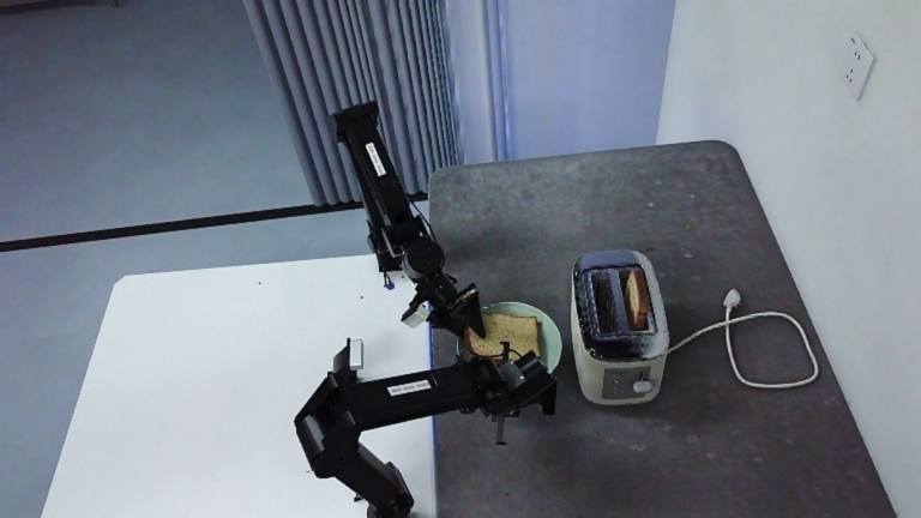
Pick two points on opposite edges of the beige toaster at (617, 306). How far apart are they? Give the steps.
Physical span ≈ 29.1 cm
Edges: (613, 250), (626, 405)
Span in the image = √((626 - 613)² + (405 - 250)²) = 156 px
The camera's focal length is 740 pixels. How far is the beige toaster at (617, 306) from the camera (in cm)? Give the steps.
Depth = focal length · physical span / span in the image = 740 · 29.1 / 156 = 138.0 cm
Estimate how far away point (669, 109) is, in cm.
245.6
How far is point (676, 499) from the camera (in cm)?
129.5
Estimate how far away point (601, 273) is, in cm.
141.0
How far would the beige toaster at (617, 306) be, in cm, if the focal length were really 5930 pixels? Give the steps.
Depth = focal length · physical span / span in the image = 5930 · 29.1 / 156 = 1106.2 cm
